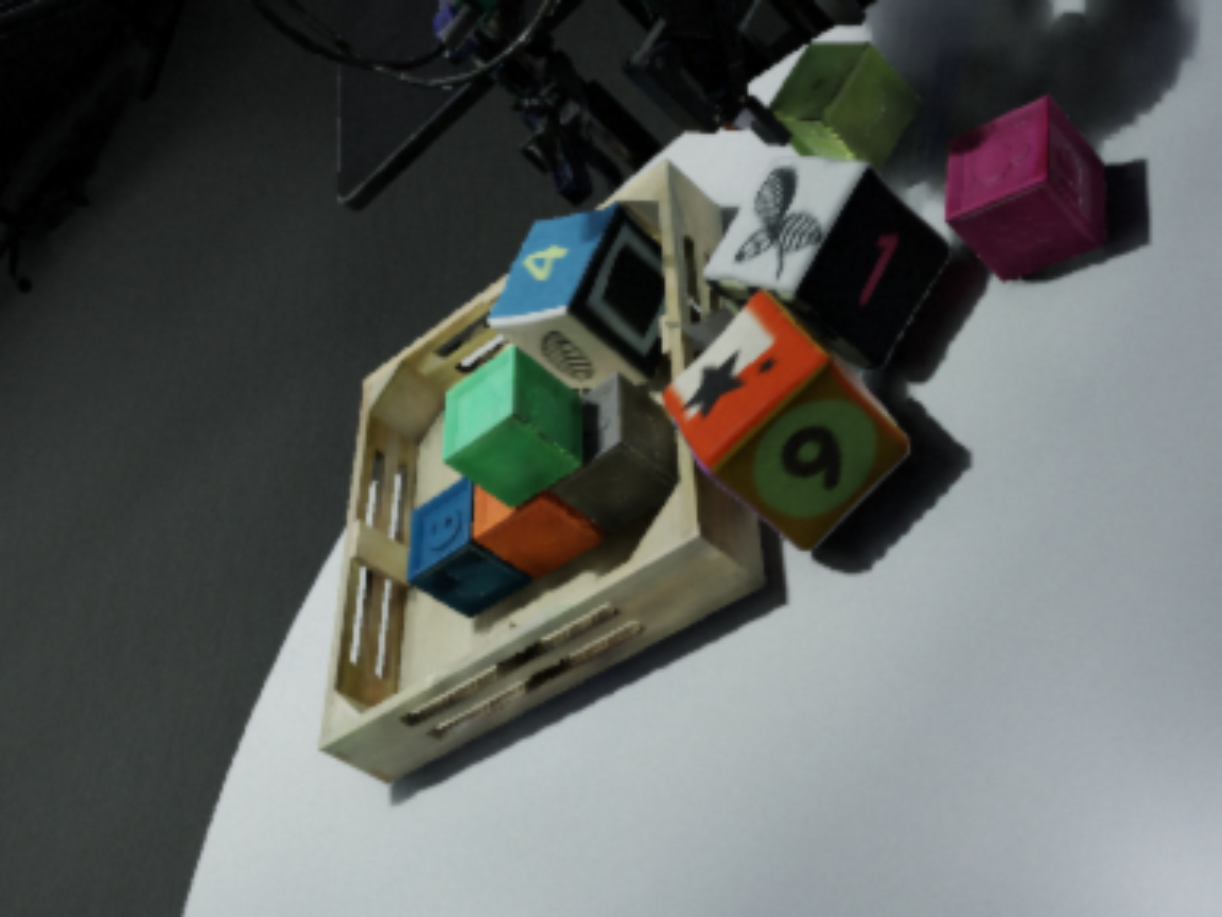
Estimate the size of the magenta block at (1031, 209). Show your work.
Actual size ≈ 7.4 cm
Endpoints: (996, 119), (1053, 263)
Apparent size = sqrt((1053 - 996)^2 + (263 - 119)^2) = 155 px
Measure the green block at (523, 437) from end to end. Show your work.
Actual size ≈ 8.3 cm
Endpoints: (455, 385), (569, 472)
Apparent size = sqrt((569 - 455)^2 + (472 - 385)^2) = 143 px
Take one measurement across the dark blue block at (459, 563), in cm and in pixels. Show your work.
Actual size ≈ 7.4 cm
Endpoints: (424, 503), (486, 609)
Apparent size = sqrt((486 - 424)^2 + (609 - 503)^2) = 123 px
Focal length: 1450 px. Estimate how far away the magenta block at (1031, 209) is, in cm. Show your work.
Depth = focal length * actual size / apparent size = 1450 * 7.4 / 155 = 69.2 cm
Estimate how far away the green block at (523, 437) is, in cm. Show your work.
Depth = focal length * actual size / apparent size = 1450 * 8.3 / 143 = 84.2 cm
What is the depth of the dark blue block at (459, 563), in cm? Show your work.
Depth = focal length * actual size / apparent size = 1450 * 7.4 / 123 = 87.2 cm
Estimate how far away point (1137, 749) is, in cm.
54.0
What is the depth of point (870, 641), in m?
0.657
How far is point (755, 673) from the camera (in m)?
0.697
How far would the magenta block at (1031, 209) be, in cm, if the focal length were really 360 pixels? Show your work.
Depth = focal length * actual size / apparent size = 360 * 7.4 / 155 = 17.2 cm
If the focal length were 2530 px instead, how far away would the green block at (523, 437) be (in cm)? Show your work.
Depth = focal length * actual size / apparent size = 2530 * 8.3 / 143 = 146.8 cm
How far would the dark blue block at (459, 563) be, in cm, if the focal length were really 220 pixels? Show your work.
Depth = focal length * actual size / apparent size = 220 * 7.4 / 123 = 13.2 cm
